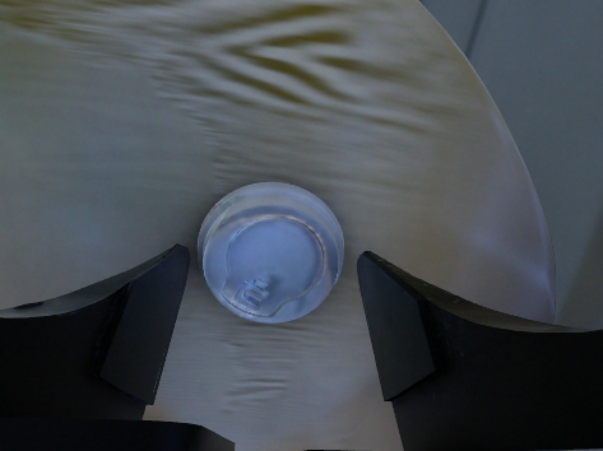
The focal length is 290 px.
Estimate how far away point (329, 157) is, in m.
0.145
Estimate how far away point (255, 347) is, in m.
0.191
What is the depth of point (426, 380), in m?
0.089
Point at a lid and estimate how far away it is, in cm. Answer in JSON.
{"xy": [240, 249], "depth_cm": 14.6}
